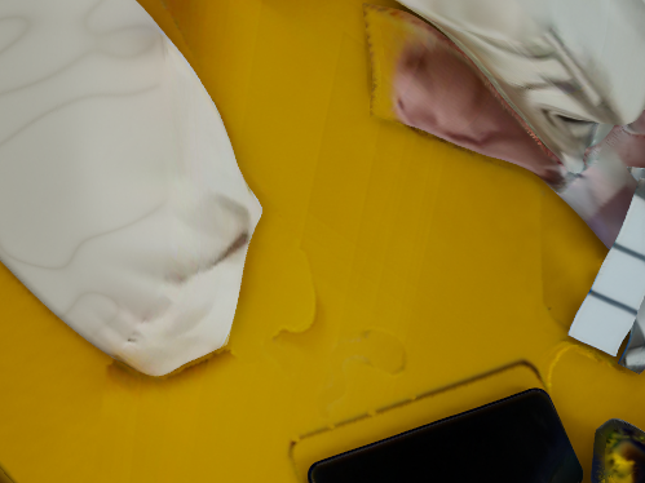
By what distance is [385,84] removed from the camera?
1.684 metres

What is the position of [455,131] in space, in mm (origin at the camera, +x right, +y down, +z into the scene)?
(96, -80, 1664)

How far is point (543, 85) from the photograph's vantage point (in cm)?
162.8

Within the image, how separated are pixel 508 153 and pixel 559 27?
0.334 ft

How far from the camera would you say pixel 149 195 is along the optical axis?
5.297 ft

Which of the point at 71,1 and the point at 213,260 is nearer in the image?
the point at 213,260

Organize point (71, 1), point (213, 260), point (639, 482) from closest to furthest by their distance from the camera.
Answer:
point (639, 482) < point (213, 260) < point (71, 1)

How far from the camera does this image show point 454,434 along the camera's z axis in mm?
1561

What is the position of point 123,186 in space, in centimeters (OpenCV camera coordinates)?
(-13.9, -3.9, 161.4)

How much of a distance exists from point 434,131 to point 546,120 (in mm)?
82

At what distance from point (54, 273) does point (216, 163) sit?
140mm

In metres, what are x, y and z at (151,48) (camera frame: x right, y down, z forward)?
(-0.125, -0.142, 1.690)

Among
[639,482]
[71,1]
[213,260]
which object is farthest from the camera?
[71,1]

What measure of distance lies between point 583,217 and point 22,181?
1.309 ft

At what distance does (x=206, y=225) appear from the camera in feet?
5.279

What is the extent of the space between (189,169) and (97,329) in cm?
13.5

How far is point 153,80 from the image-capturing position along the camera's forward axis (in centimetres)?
167.2

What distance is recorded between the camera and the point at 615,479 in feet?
4.932

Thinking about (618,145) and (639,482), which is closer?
(639,482)

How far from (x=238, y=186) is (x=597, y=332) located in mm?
274

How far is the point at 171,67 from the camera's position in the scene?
5.518 ft

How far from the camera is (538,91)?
64.33 inches

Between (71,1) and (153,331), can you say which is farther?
(71,1)
